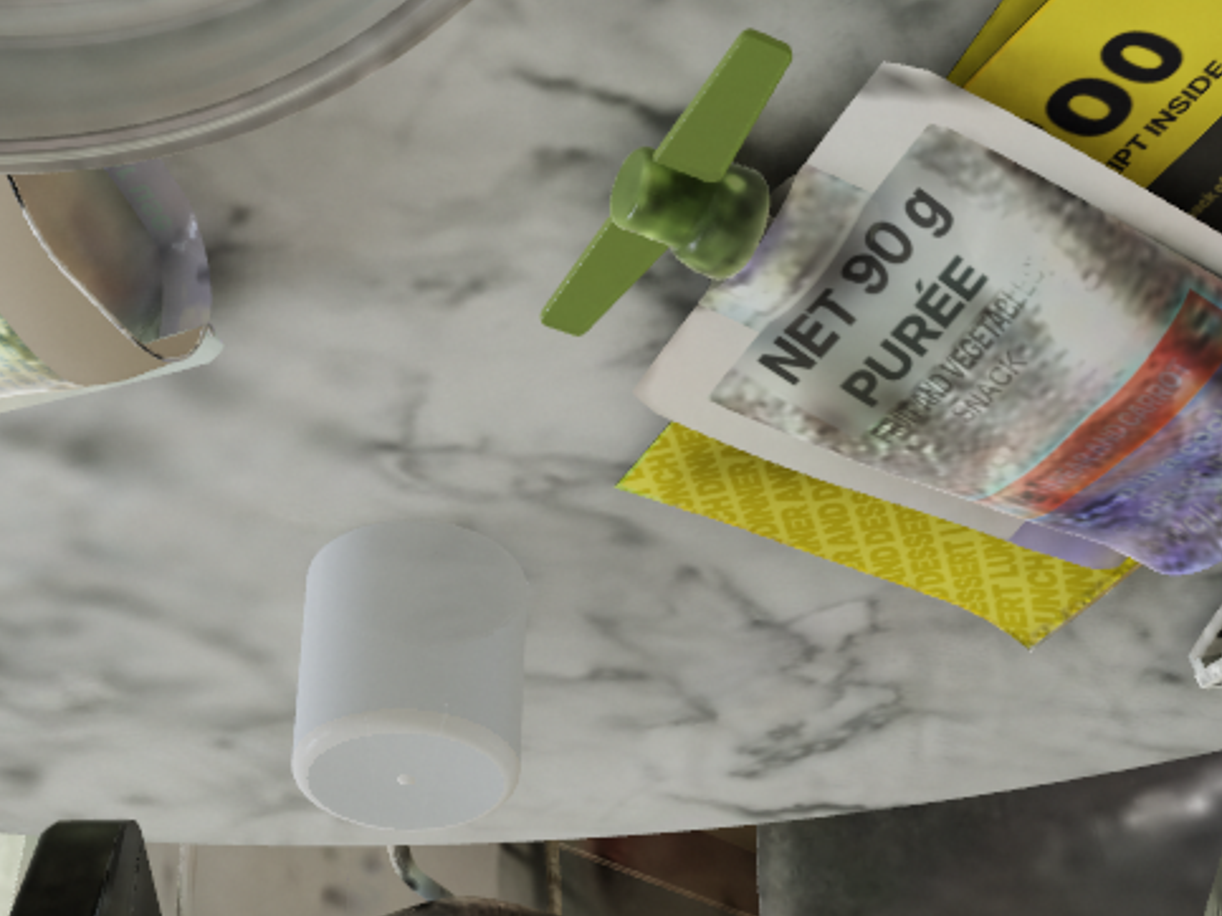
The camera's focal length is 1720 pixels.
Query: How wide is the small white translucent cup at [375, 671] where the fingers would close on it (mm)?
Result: The small white translucent cup at [375, 671]: about 44 mm.
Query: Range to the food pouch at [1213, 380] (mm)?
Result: It's about 284 mm away.
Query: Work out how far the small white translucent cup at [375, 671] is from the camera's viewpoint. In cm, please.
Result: Its depth is about 32.7 cm.
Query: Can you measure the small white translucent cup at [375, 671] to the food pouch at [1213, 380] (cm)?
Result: My estimate is 15.9 cm.
